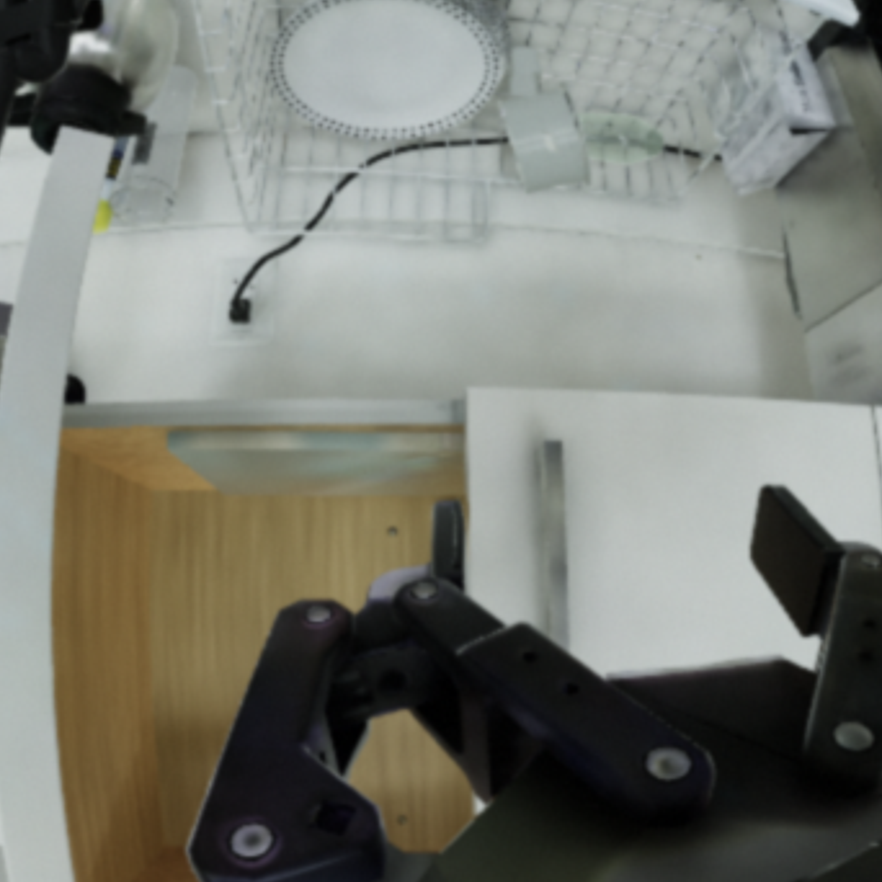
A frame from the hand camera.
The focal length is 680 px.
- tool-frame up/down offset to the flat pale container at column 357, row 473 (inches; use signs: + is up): -6
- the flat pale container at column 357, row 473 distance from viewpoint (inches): 22
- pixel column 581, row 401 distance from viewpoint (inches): 18
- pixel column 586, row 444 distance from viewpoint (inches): 18
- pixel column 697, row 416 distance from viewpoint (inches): 19
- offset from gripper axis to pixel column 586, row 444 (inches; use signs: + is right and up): +2, -3
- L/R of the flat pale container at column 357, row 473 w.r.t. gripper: left
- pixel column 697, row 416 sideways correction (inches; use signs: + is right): +5
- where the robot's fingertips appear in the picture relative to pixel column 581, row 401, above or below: below
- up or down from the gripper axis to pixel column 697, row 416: down
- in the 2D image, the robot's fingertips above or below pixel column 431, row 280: below
